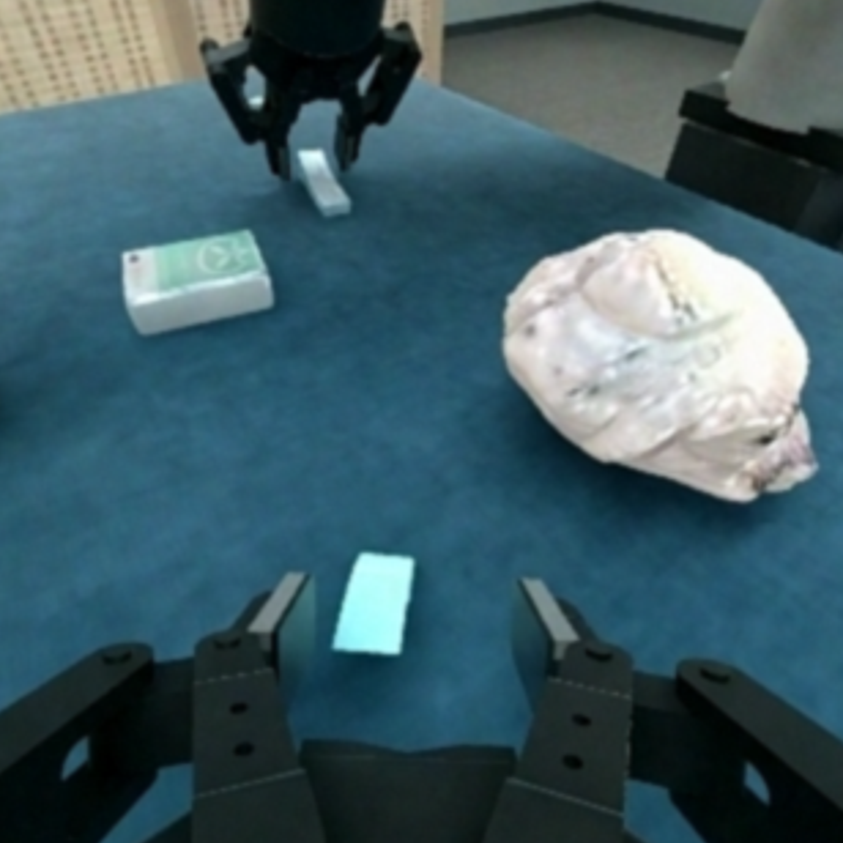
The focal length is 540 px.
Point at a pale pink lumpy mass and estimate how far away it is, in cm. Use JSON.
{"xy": [715, 379], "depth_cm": 17.0}
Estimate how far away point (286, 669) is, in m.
0.118
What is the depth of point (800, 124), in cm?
44.4
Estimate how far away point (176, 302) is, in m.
0.287
